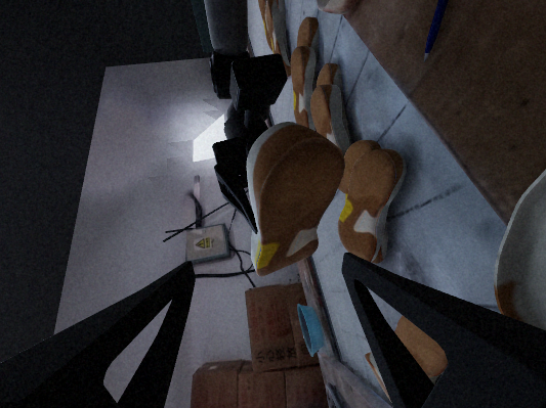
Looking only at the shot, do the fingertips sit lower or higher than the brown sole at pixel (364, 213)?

Lower

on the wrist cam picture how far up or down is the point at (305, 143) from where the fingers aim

Up by 6.3 cm

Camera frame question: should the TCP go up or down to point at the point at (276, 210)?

Up

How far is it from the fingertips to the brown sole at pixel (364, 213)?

31.2 cm

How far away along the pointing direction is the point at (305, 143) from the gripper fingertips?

4.1 cm

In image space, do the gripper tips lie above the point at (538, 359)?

Yes

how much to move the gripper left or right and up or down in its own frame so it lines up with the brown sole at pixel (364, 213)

Right by 19.3 cm / down by 8.6 cm

